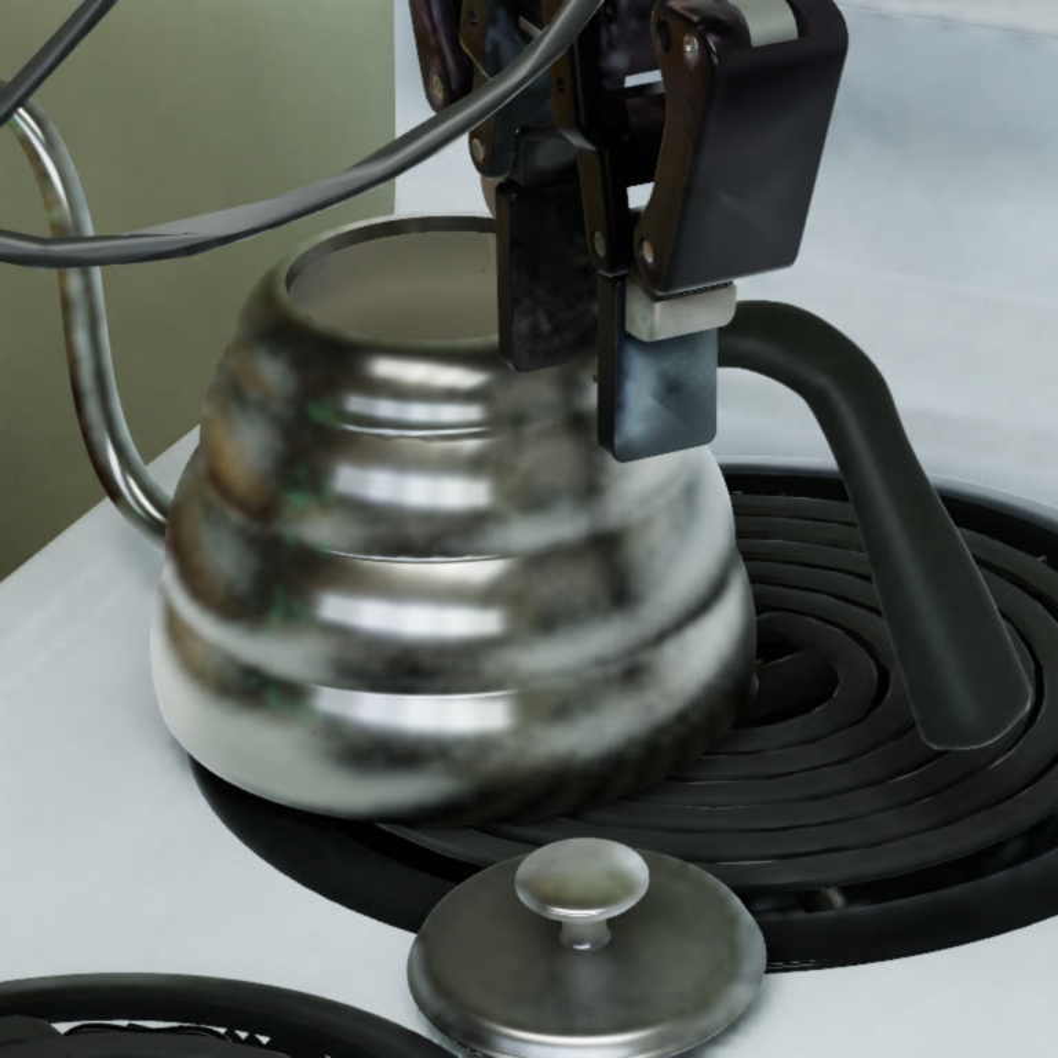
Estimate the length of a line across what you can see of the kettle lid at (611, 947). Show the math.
True span ~ 7.4 cm
Edge pixels: (410, 947), (765, 947)
Span in pixels = 765 - 410 = 355 px
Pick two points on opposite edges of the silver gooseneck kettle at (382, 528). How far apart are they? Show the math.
True span ~ 12.5 cm
Edge pixels: (165, 564), (721, 474)
Span in pixels = sqrt((721 - 165)**2 + (564 - 474)**2) = 563 px
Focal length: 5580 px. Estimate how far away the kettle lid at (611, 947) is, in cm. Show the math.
Depth = focal length * true span / span in pixels = 5580 * 7.4 / 355 = 116.3 cm
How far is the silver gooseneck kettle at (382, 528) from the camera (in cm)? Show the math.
Depth = focal length * true span / span in pixels = 5580 * 12.5 / 563 = 123.9 cm
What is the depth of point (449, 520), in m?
1.196
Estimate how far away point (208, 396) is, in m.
1.237
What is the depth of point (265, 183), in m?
1.683
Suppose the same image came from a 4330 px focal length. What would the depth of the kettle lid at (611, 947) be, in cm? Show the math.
Depth = focal length * true span / span in pixels = 4330 * 7.4 / 355 = 90.3 cm
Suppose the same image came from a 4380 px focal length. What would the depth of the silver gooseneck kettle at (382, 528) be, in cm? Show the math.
Depth = focal length * true span / span in pixels = 4380 * 12.5 / 563 = 97.2 cm
